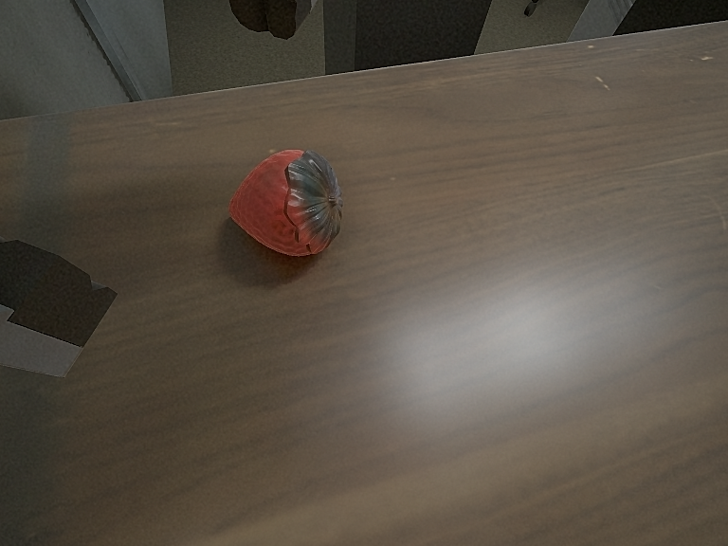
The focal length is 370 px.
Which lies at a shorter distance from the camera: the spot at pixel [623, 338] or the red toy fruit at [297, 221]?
red toy fruit at [297, 221]
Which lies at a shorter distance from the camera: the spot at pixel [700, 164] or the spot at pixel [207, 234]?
spot at pixel [207, 234]
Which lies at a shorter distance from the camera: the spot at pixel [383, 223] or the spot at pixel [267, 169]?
spot at pixel [267, 169]
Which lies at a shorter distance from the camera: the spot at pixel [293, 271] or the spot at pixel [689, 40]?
spot at pixel [293, 271]
